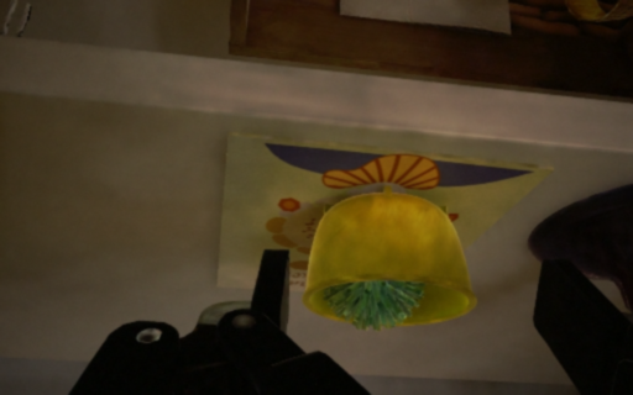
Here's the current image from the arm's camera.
Q: Estimate how much forward motion is left before the fingertips draw even with the spot at pixel x=220, y=137. In inches, please. Format: JSON
A: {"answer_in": 0.5}
Q: If the end effector travels 7 in straight along where it's pointed, does it stop short of the spot at pixel x=345, y=49? Format: JSON
A: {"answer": true}
Q: The gripper tips — how far from the spot at pixel x=113, y=315 in inches? Format: JSON
A: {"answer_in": 9.8}
Q: Align with the spot at pixel x=220, y=137: left or right? Format: JSON
A: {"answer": "left"}
Q: how much do i slide the jaws over and up or down so they're lined up on the spot at pixel x=345, y=49
In inches, please. Format: JSON Positive means left and down.
A: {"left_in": 0.4, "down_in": -1.9}
Q: What is the vertical displacement of the spot at pixel x=220, y=137 from the gripper axis in the gripper frame in inches? Format: JSON Positive means down.
A: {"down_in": -1.5}
